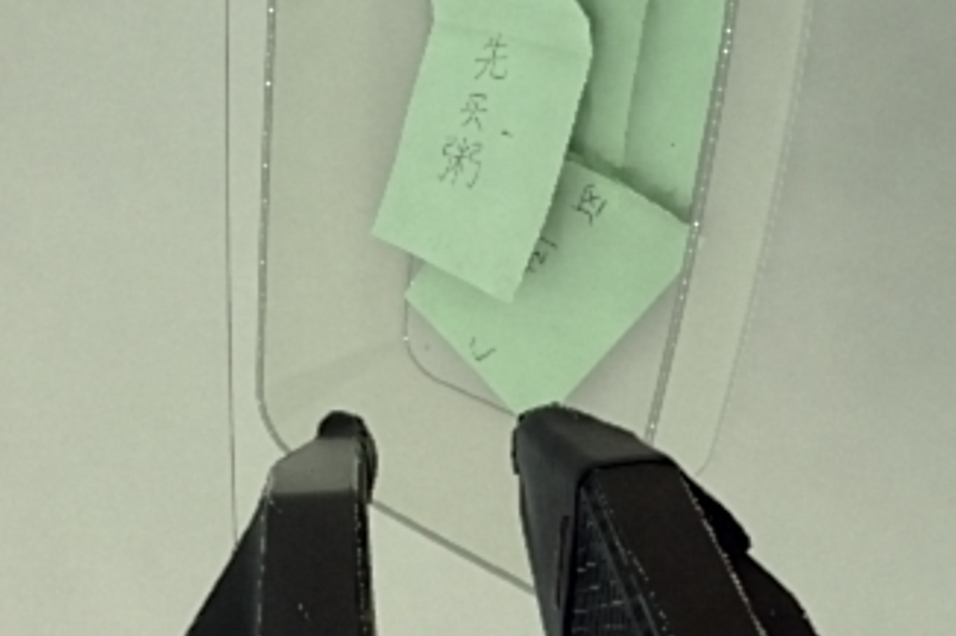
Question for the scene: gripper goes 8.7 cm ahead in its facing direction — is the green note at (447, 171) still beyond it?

Yep

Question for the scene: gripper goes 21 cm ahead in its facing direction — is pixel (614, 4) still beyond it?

Nope

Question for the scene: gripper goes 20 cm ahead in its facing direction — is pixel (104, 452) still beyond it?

Yep

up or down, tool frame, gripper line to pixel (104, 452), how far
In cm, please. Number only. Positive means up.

-18.4

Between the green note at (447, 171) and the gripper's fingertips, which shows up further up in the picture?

The green note at (447, 171)

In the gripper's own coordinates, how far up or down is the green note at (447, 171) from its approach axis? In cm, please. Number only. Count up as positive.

-1.2

